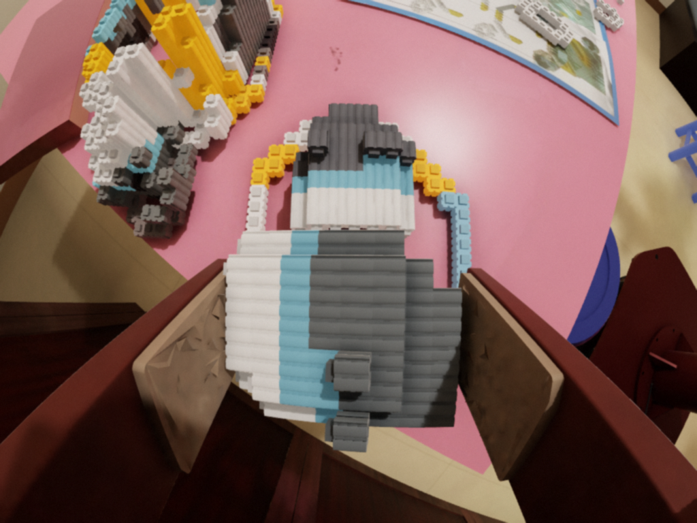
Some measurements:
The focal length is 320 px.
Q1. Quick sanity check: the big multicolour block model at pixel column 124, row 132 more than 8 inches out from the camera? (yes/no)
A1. no

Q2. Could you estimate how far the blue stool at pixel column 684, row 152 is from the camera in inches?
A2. 28.0

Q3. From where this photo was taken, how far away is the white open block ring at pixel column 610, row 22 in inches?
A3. 5.5

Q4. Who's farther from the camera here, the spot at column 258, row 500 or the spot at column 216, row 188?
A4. spot at column 258, row 500

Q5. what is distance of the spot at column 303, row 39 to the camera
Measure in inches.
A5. 5.2

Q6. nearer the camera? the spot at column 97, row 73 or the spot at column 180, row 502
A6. spot at column 97, row 73

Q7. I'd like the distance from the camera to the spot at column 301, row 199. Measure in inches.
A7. 4.0

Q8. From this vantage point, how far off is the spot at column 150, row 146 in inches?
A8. 4.0

